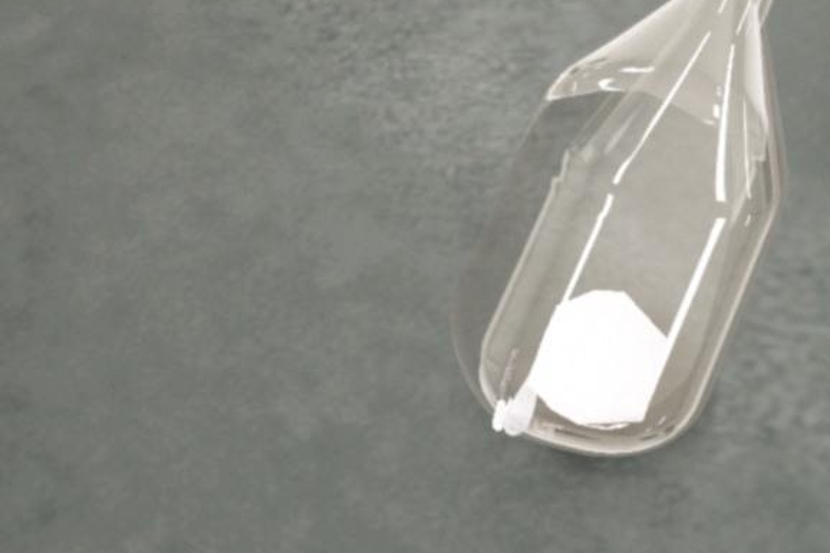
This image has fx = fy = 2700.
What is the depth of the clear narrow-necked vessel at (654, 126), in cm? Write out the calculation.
Actual size: about 3.5 cm
Endpoints: (548, 84), (788, 180)
Size in the image = sqrt((788 - 548)^2 + (180 - 84)^2) = 258 px
Distance = focal length * actual size / size in the image = 2700 * 3.5 / 258 = 36.6 cm
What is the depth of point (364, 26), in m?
0.42
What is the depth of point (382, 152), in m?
0.40
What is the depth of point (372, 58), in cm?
41.4
